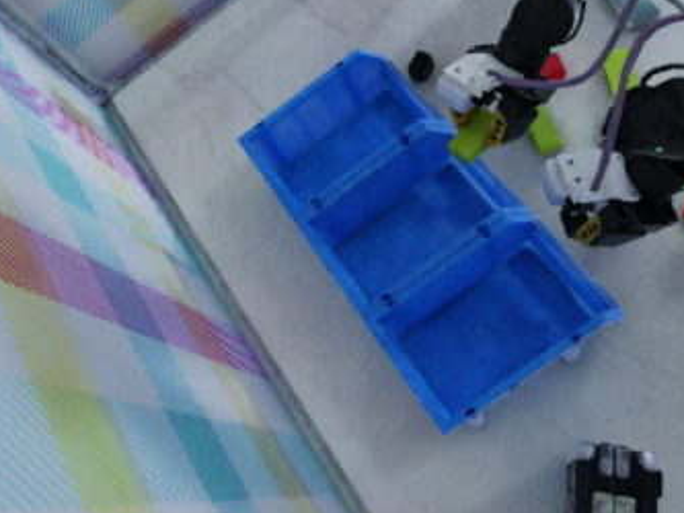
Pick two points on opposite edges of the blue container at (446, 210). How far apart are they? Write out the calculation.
Physical size: about 23.7 cm
Edge pixels: (328, 270), (484, 163)
Size in pixels = sqrt((484 - 328)^2 + (270 - 163)^2) = 189 px
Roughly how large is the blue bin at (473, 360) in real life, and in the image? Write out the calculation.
Physical size: about 23.4 cm
Edge pixels: (406, 383), (576, 261)
Size in pixels = sqrt((576 - 406)^2 + (383 - 261)^2) = 209 px
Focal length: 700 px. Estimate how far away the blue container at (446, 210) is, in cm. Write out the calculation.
Distance from the camera = focal length * physical size / size in pixels = 700 * 23.7 / 189 = 87.8 cm
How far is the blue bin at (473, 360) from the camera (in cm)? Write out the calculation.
Distance from the camera = focal length * physical size / size in pixels = 700 * 23.4 / 209 = 78.4 cm
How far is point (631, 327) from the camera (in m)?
0.800
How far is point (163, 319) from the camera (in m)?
0.749
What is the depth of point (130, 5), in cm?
115.9
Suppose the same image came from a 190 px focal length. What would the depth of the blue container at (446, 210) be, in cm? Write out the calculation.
Distance from the camera = focal length * physical size / size in pixels = 190 * 23.7 / 189 = 23.8 cm
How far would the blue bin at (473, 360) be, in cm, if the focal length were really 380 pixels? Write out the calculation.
Distance from the camera = focal length * physical size / size in pixels = 380 * 23.4 / 209 = 42.5 cm
